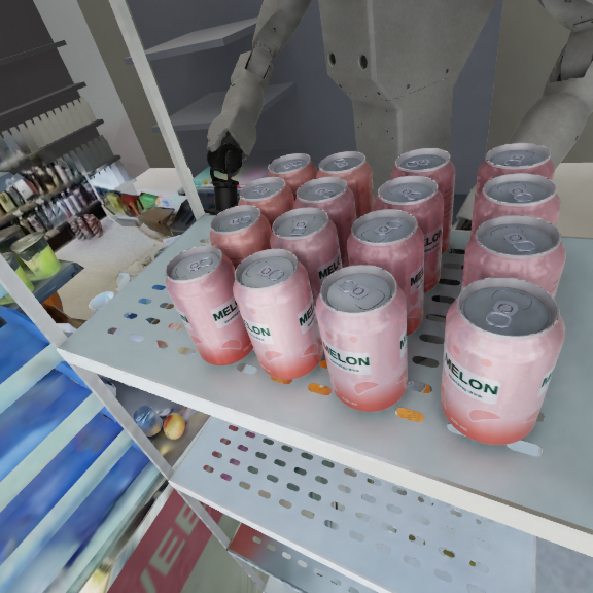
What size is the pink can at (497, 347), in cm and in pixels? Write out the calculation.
Physical size ≈ 11.7 cm
Endpoints: (468, 437), (521, 279)
Size in the image = √((521 - 468)² + (437 - 279)²) = 167 px
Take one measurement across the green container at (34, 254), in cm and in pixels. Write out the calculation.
Physical size ≈ 14.0 cm
Endpoints: (24, 235), (46, 276)
Size in the image = √((46 - 24)² + (276 - 235)²) = 47 px
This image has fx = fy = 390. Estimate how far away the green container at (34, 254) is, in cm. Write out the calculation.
Distance = focal length × physical size / size in the image = 390 × 14.0 / 47 = 116.2 cm
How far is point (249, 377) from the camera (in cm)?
38.6
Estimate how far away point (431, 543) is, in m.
0.55
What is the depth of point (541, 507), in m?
0.25
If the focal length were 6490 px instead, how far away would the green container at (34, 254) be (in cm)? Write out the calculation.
Distance = focal length × physical size / size in the image = 6490 × 14.0 / 47 = 1933.2 cm
